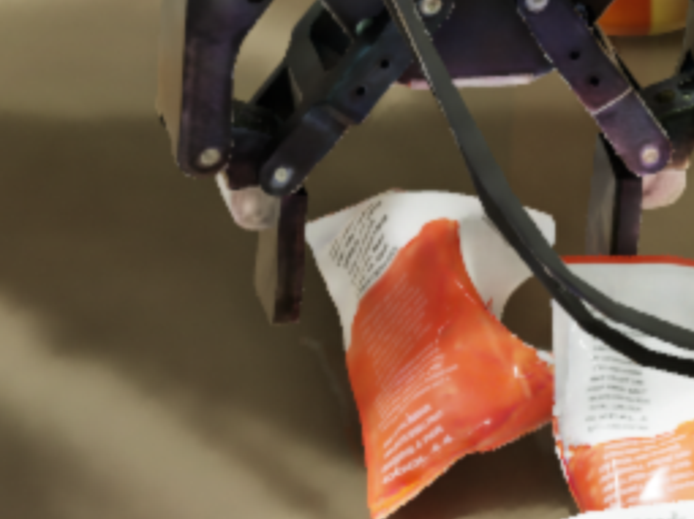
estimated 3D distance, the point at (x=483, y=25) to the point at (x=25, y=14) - 0.24 m.
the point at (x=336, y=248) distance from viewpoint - 1.51 m.
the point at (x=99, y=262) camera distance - 1.54 m.
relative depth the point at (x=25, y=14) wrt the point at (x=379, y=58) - 0.21 m.
